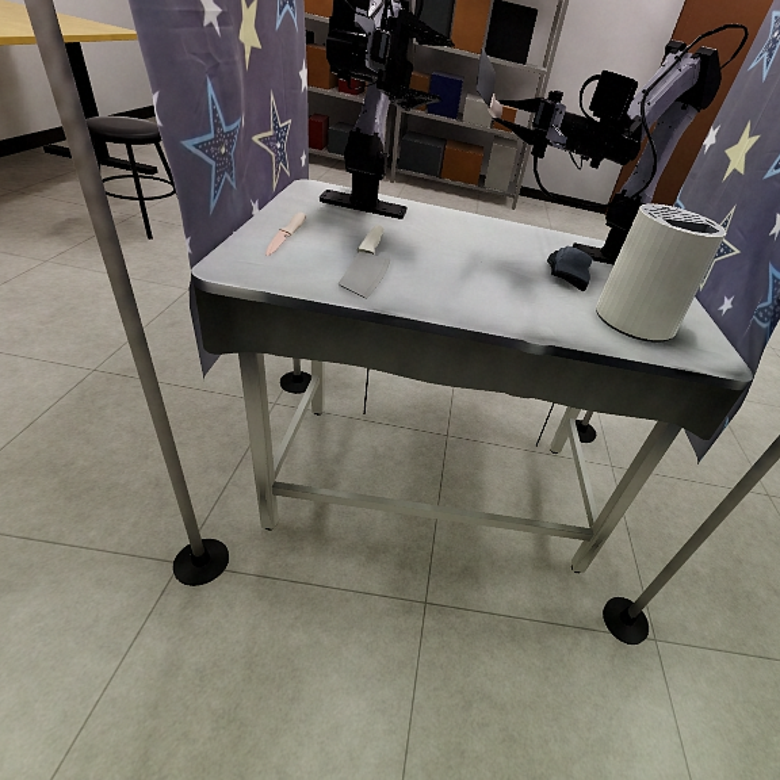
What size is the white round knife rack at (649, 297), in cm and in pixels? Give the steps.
Real size ≈ 23.7 cm
Edge pixels: (630, 337), (686, 211)
Size in the image = √((686 − 630)² + (337 − 211)²) = 138 px
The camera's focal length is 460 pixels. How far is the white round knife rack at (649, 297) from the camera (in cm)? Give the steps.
Distance = focal length × real size / size in the image = 460 × 23.7 / 138 = 79.0 cm
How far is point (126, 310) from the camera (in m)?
0.684
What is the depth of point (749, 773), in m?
1.003
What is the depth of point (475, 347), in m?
0.787
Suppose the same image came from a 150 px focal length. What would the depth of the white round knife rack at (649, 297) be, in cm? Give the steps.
Distance = focal length × real size / size in the image = 150 × 23.7 / 138 = 25.8 cm
